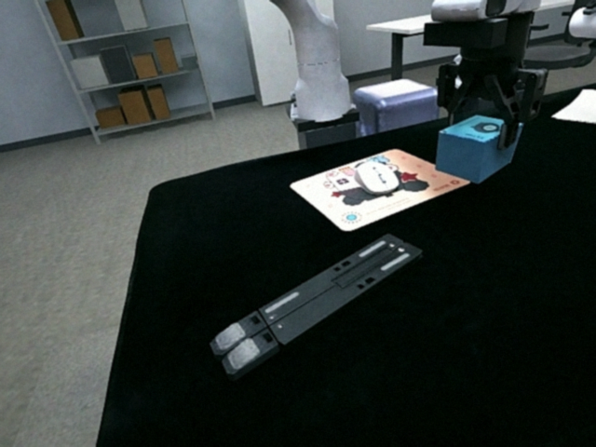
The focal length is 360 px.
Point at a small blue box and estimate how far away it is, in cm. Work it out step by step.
Pixel: (463, 142)
Opposite edges: (437, 142), (512, 155)
Size in pixels = sqrt((512 - 437)**2 + (155 - 142)**2) = 76 px
Actual size ~ 11.6 cm
Distance from the camera = focal length * actual size / size in pixels = 360 * 11.6 / 76 = 54.9 cm
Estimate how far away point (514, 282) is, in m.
0.42
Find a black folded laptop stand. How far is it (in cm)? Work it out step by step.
Pixel: (321, 298)
Opposite edges: (219, 361), (412, 245)
Size in pixels = sqrt((412 - 219)**2 + (361 - 245)**2) = 225 px
Actual size ~ 27.9 cm
Distance from the camera = focal length * actual size / size in pixels = 360 * 27.9 / 225 = 44.6 cm
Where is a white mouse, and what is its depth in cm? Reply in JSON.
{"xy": [370, 178], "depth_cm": 63.9}
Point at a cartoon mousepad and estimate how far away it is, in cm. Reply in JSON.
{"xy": [344, 202], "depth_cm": 62.5}
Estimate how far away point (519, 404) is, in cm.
30.9
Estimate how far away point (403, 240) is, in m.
0.52
